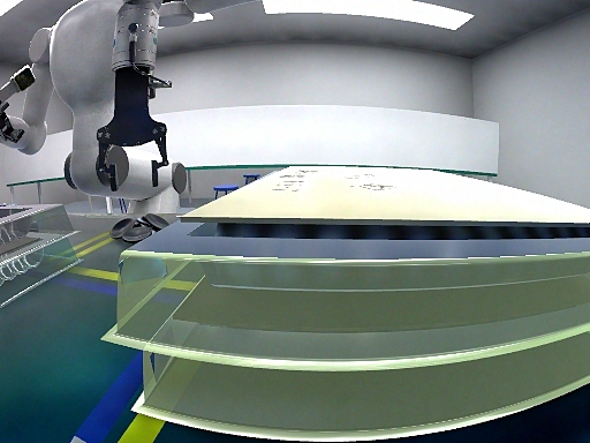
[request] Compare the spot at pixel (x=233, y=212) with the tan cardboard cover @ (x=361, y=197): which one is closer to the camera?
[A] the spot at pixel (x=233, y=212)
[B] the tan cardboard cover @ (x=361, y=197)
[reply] A
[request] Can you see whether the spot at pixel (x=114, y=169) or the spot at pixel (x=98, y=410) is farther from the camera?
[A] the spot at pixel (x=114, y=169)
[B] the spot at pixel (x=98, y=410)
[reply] A
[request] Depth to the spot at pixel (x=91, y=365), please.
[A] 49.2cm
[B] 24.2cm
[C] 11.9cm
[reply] C
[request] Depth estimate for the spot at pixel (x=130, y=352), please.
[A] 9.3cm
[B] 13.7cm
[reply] B
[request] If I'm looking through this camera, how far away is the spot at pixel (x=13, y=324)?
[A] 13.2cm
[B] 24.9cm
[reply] A
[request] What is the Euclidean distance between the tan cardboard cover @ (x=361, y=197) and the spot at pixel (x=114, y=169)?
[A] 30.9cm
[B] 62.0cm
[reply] A
